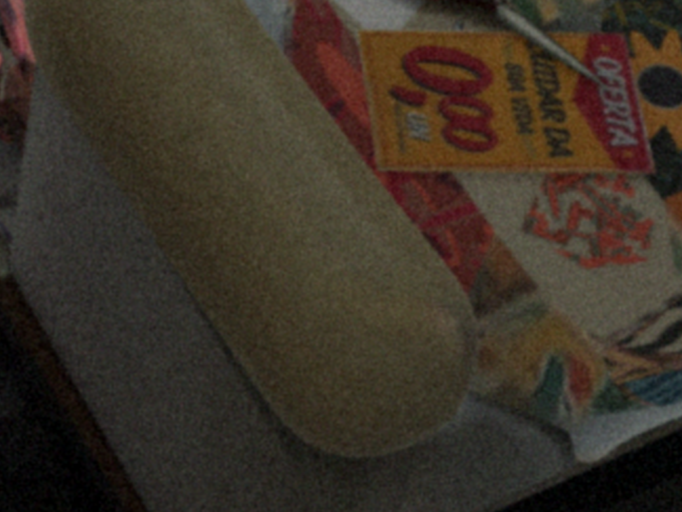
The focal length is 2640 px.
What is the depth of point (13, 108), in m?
1.99
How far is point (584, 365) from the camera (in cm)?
161.6
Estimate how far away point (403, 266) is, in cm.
152.6
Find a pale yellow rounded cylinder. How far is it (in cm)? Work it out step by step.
Position in the image: (325, 312)
Edge pixels: (160, 248), (332, 119)
Apparent span = sqrt((332 - 160)^2 + (248 - 119)^2) = 215 px
Physical span: about 13.1 cm
Depth = focal length * physical span / apparent span = 2640 * 13.1 / 215 = 160.9 cm
